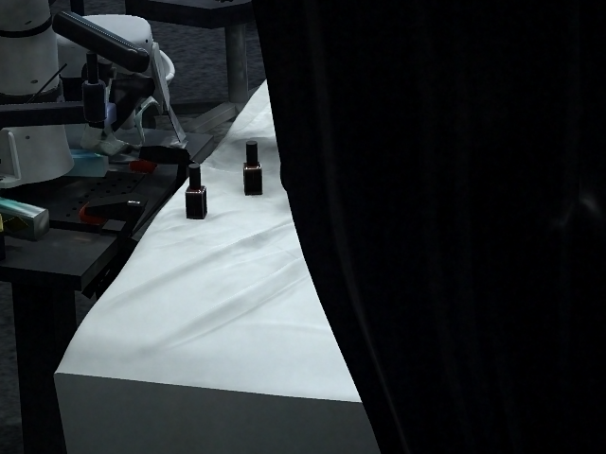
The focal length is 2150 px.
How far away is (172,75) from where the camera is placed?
356.3 centimetres

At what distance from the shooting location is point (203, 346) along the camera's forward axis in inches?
109.16

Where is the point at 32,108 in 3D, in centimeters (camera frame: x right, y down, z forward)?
(-34.2, -15.0, 272.7)

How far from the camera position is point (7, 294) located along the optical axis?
4785 mm

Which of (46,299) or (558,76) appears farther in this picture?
(46,299)

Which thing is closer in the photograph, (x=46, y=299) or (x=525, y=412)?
(x=525, y=412)

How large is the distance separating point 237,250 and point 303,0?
2.949 feet

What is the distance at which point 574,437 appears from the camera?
7.459ft

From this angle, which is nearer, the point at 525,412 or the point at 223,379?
the point at 525,412

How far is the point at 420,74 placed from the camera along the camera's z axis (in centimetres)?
215.3

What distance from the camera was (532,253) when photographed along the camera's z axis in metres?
2.18

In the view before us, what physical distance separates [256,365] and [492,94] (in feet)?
2.29

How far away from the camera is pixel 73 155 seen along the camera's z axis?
347.2 cm

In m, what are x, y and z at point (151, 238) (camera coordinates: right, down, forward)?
(-0.217, 0.017, 3.074)

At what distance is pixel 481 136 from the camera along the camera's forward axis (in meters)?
2.18

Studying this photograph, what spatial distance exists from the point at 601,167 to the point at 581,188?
0.04 m

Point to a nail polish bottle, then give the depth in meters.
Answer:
(196, 200), 3.122 meters

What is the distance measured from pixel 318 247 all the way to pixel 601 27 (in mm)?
392
